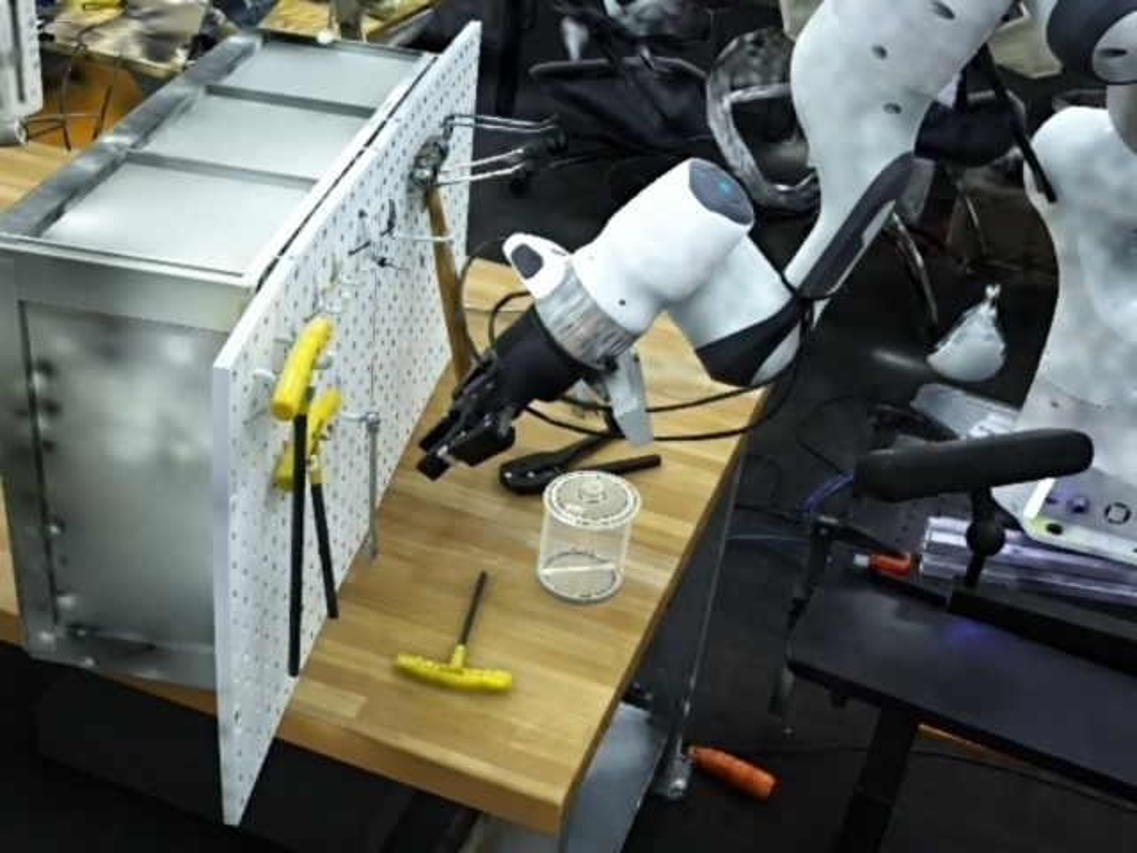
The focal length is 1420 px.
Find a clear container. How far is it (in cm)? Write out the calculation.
Position in the image: (574, 503)
Edges: (543, 501), (641, 501)
Apparent size = 641 − 543 = 98 px
True size ≈ 9.3 cm
Depth = focal length × true size ÷ apparent size = 1420 × 9.3 ÷ 98 = 134.8 cm
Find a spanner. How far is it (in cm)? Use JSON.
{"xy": [373, 537], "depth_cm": 129.4}
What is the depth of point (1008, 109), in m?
1.22
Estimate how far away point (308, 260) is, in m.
1.06
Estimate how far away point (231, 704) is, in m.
1.03
